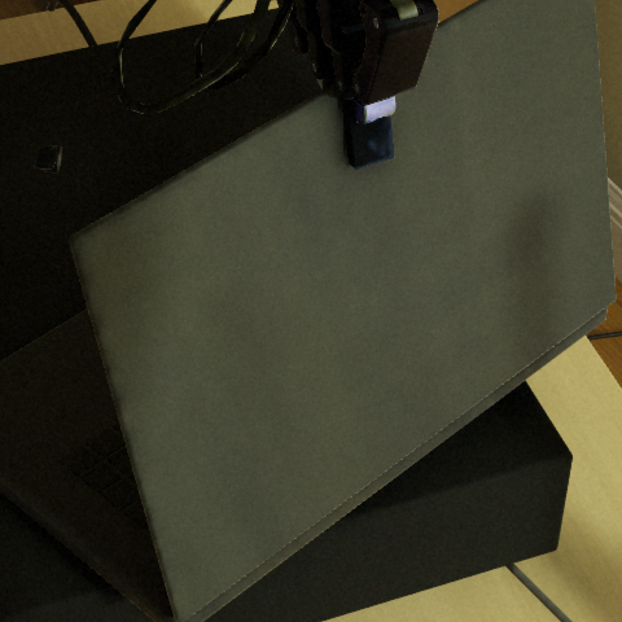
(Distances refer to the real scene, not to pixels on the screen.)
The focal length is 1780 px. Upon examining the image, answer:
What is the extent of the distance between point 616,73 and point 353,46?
1624mm

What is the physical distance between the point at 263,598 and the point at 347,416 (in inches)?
5.68

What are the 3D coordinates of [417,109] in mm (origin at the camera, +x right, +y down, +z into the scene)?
(52, -99, 875)

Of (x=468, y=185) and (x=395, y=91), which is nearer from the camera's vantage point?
(x=395, y=91)

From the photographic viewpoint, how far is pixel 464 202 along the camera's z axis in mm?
923

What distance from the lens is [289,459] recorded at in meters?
0.896

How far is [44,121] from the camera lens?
1235 mm

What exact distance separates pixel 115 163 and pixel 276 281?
38.3cm

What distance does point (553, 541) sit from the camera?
1.068m

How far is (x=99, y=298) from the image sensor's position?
30.51 inches

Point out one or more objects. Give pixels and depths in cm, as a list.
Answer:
- laptop (271, 386): 86.9 cm

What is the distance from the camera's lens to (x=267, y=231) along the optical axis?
0.832 metres

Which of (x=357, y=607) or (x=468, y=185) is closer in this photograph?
(x=468, y=185)

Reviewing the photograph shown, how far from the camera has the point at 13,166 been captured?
1.199 m

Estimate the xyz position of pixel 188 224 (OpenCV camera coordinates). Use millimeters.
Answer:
(-55, -38, 796)

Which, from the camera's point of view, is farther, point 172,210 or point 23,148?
point 23,148

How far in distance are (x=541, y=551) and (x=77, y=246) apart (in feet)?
1.409

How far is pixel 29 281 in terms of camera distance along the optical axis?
111.8 cm
